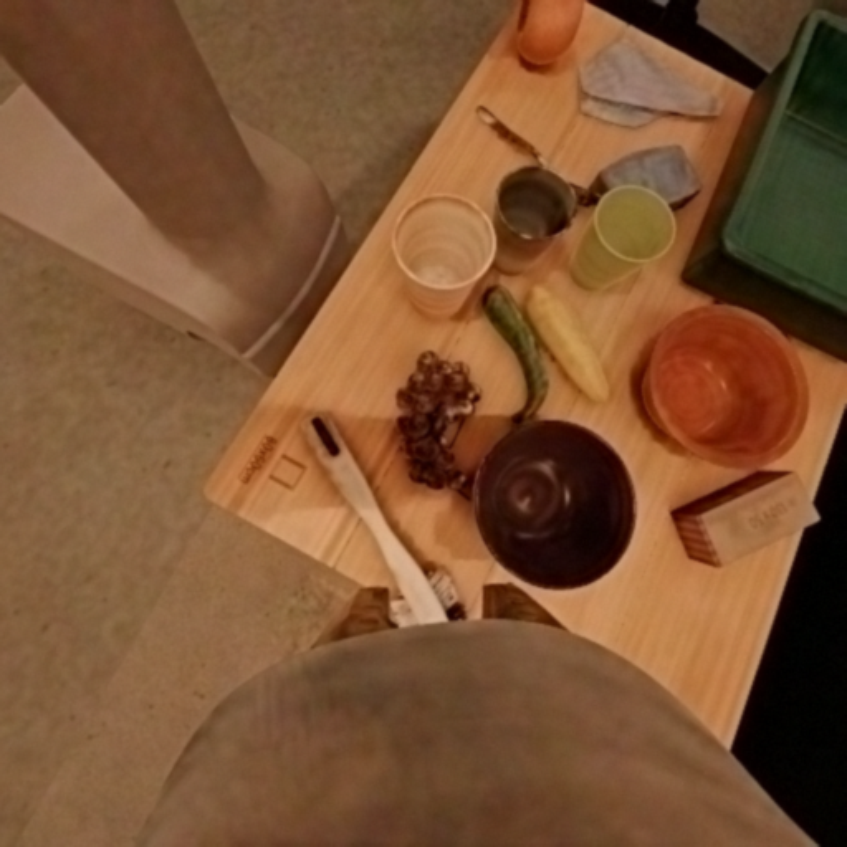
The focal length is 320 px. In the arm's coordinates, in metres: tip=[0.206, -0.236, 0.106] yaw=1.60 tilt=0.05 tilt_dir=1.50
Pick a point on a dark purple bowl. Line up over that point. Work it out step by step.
Dark purple bowl: pixel (569, 512)
Going straight down, the gripper lands at: (421, 530)
Offset right in the picture ≈ 0.155 m
Offset up in the picture ≈ 0.019 m
Picture right, in the arm's axes = (cos(yaw), sin(yaw)) = (cos(1.60), sin(1.60)) = (-0.029, 1.000)
Picture up, in the arm's axes = (-sin(yaw), cos(yaw)) = (-1.000, -0.029)
Move = offset right × picture right + offset up × picture up = 0.155 × (-0.029, 1.000) + 0.019 × (-1.000, -0.029) = (-0.023, 0.154) m
Target = tip + move = (0.206, -0.236) + (-0.023, 0.154) = (0.183, -0.082) m
Distance to move = √((-0.023)² + 0.154²) = 0.156 m
Already lined up (within 0.02 m)? 0.156 ≥ 0.02, so no
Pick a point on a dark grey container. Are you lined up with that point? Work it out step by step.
Dark grey container: pixel (521, 192)
Going straight down, the gripper lands at: (421, 530)
Offset right in the picture ≈ 0.100 m
Offset up in the picture ≈ 0.348 m
Picture right, in the arm's axes = (cos(yaw), sin(yaw)) = (cos(1.60), sin(1.60)) = (-0.029, 1.000)
Picture up, in the arm's axes = (-sin(yaw), cos(yaw)) = (-1.000, -0.029)
Move = offset right × picture right + offset up × picture up = 0.100 × (-0.029, 1.000) + 0.348 × (-1.000, -0.029) = (-0.351, 0.090) m
Target = tip + move = (0.206, -0.236) + (-0.351, 0.090) = (-0.145, -0.146) m
Distance to move = √((-0.351)² + 0.090²) = 0.362 m
Lined up (within 0.02 m)? 0.362 ≥ 0.02, so no
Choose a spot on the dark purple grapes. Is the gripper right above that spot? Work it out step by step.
Dark purple grapes: pixel (429, 422)
Going straight down, the gripper lands at: (421, 530)
Offset right in the picture ≈ 0.006 m
Offset up in the picture ≈ 0.112 m
Picture right, in the arm's axes = (cos(yaw), sin(yaw)) = (cos(1.60), sin(1.60)) = (-0.029, 1.000)
Picture up, in the arm's axes = (-sin(yaw), cos(yaw)) = (-1.000, -0.029)
Move = offset right × picture right + offset up × picture up = 0.006 × (-0.029, 1.000) + 0.112 × (-1.000, -0.029) = (-0.112, 0.003) m
Target = tip + move = (0.206, -0.236) + (-0.112, 0.003) = (0.094, -0.233) m
Distance to move = √((-0.112)² + 0.003²) = 0.112 m
Lined up (within 0.02 m)? 0.112 ≥ 0.02, so no
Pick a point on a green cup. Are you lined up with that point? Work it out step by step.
Green cup: pixel (629, 214)
Going straight down, the gripper lands at: (421, 530)
Offset right in the picture ≈ 0.216 m
Offset up in the picture ≈ 0.332 m
Picture right, in the arm's axes = (cos(yaw), sin(yaw)) = (cos(1.60), sin(1.60)) = (-0.029, 1.000)
Picture up, in the arm's axes = (-sin(yaw), cos(yaw)) = (-1.000, -0.029)
Move = offset right × picture right + offset up × picture up = 0.216 × (-0.029, 1.000) + 0.332 × (-1.000, -0.029) = (-0.338, 0.206) m
Target = tip + move = (0.206, -0.236) + (-0.338, 0.206) = (-0.132, -0.030) m
Distance to move = √((-0.338)² + 0.206²) = 0.396 m
Lined up (within 0.02 m)? 0.396 ≥ 0.02, so no
